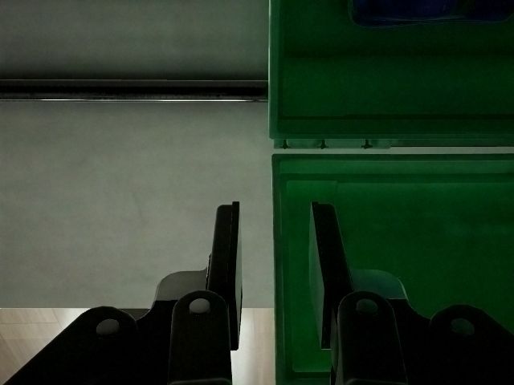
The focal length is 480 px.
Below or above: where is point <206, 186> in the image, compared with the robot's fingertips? Above
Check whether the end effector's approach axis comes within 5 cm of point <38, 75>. No
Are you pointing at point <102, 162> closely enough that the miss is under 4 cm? No
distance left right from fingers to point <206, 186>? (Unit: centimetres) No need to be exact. 3 cm to the left
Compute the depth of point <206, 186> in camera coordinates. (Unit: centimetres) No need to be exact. 25 cm
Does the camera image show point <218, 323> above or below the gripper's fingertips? Below
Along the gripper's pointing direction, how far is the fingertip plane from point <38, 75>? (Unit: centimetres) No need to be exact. 9 cm
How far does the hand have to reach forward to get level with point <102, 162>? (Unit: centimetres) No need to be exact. 9 cm
